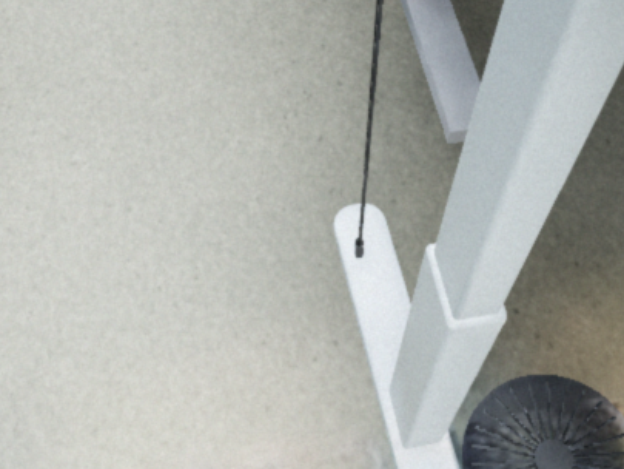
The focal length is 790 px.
Check which of the round floor air vent located at column 549, row 434 and pixel column 82, row 229 is farther from the camera.
Pixel column 82, row 229
What's the distance to pixel column 190, row 170 from the camera position?
About 117.7 cm
Compare the depth of pixel column 370, row 358 and pixel column 404, row 131; which is closer to the camera?
Pixel column 370, row 358
Determine the distance from the round floor air vent located at column 549, row 434 to pixel column 82, row 229.
About 68.6 cm
What's the depth to pixel column 418, row 0?
About 130.7 cm
How far off is pixel column 117, row 110 from whoever took this picture?
About 123.5 cm
